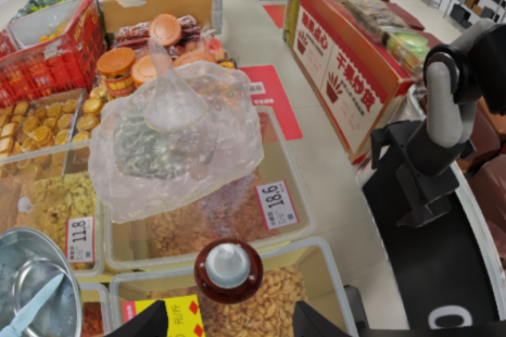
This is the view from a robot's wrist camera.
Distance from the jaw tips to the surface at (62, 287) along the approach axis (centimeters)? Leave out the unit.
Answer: 14.9
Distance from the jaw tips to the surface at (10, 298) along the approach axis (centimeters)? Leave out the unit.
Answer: 11.0
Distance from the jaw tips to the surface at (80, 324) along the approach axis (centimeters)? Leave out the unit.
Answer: 8.3
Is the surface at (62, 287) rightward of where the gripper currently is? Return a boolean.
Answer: False
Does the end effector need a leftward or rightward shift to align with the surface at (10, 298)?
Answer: left
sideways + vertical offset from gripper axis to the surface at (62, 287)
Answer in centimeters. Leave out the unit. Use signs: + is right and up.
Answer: -23.4, -15.6
